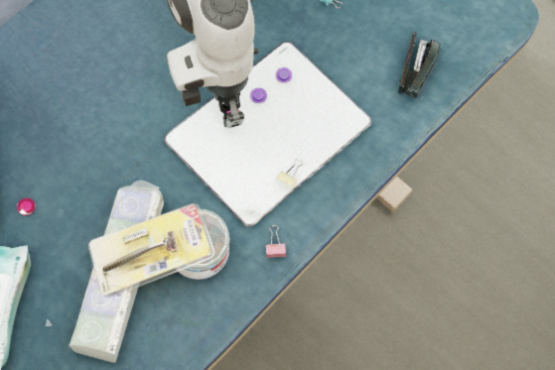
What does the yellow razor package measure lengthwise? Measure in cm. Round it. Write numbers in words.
nineteen centimetres
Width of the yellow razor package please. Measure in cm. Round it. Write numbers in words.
ten centimetres
